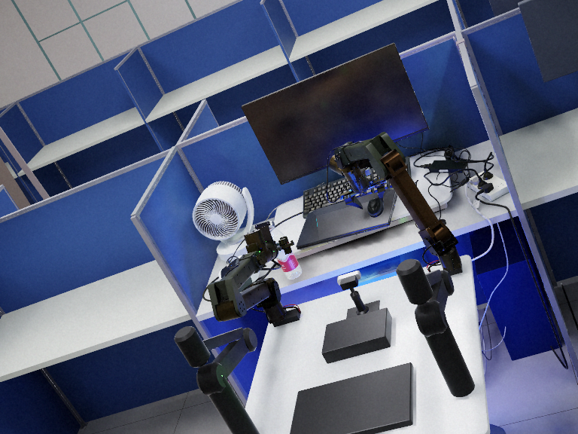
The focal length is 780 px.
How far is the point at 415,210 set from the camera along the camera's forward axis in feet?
7.692

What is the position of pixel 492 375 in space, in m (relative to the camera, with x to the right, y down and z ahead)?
(0.793, 0.617, 3.044)

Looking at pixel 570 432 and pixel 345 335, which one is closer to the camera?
pixel 345 335

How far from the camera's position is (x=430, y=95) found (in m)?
2.999

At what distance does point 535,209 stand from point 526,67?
60.2cm

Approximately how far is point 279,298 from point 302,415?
525mm

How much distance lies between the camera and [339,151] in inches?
100.80

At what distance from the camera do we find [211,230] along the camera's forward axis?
3132 mm

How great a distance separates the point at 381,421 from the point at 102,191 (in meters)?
1.861

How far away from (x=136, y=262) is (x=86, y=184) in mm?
425

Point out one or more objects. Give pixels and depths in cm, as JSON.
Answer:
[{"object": "black computer monitor", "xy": [368, 107], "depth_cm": 288.0}]

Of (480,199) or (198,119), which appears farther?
(198,119)

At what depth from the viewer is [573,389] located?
279.9 cm

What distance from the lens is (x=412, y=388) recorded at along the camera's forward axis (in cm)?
200.9

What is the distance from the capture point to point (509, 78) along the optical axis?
9.628 ft

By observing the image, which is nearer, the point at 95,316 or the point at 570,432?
the point at 570,432

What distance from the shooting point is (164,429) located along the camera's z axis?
12.167ft

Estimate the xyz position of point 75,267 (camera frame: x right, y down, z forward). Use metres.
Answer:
(-0.975, 0.229, 3.569)
